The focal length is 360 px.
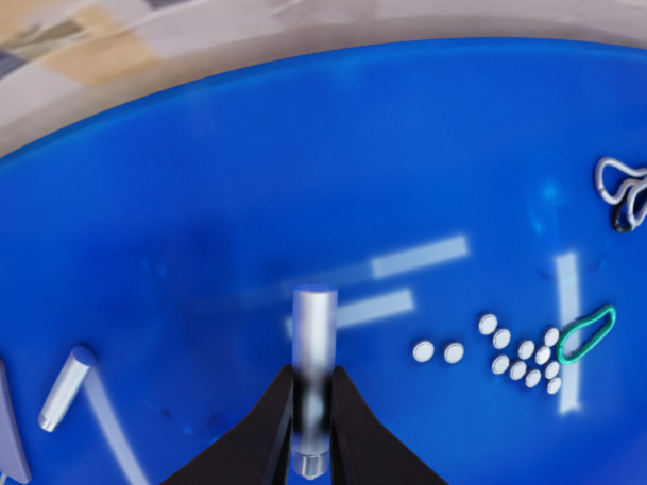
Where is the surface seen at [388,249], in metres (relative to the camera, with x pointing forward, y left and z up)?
(0.141, -0.026, -0.003)

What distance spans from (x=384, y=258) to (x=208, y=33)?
118 mm

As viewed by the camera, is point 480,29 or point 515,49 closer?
point 515,49

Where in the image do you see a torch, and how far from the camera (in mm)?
(315,384), 95 mm

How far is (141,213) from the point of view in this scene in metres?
0.137

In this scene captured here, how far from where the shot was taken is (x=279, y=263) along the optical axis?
0.140 m

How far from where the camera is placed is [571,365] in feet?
0.487

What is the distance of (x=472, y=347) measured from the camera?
0.476ft

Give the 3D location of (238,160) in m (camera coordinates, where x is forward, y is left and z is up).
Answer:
(0.136, 0.034, 0.033)

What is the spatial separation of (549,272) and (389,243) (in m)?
0.081

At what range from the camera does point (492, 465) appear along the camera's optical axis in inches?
5.95

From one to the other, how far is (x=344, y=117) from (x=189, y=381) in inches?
5.16

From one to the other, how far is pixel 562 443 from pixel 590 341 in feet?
0.214

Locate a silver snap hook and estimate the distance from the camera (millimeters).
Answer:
(598,169), 138 millimeters

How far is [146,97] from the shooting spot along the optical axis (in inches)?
5.23

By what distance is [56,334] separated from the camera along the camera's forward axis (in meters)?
0.139

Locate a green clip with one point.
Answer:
(560, 347)

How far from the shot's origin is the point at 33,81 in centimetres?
11.1

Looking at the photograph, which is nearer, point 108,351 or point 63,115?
point 108,351
